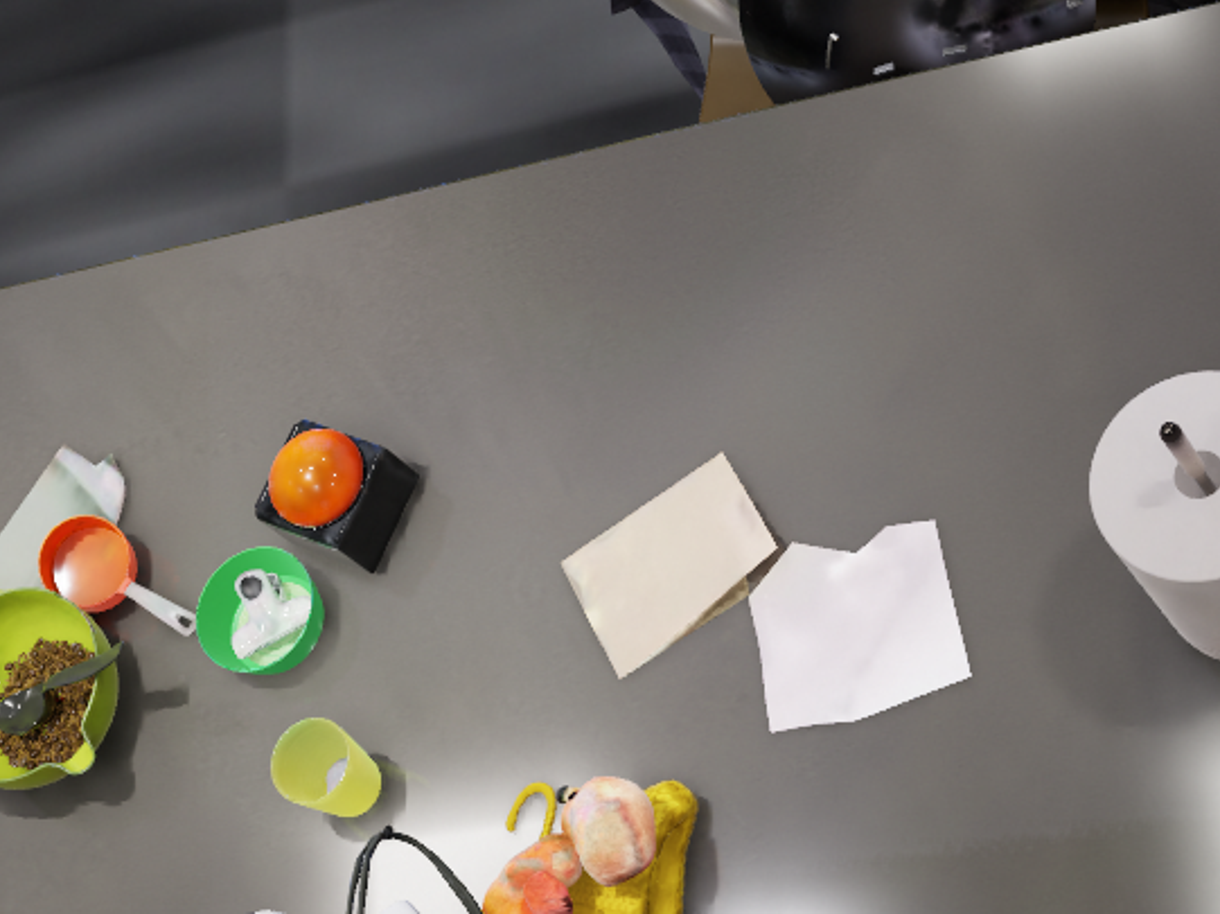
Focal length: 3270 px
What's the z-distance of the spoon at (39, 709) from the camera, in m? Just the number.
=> 3.06
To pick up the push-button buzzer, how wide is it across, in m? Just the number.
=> 0.13
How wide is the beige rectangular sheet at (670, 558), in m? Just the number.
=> 0.17
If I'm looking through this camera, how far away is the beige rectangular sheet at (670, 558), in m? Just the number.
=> 2.84
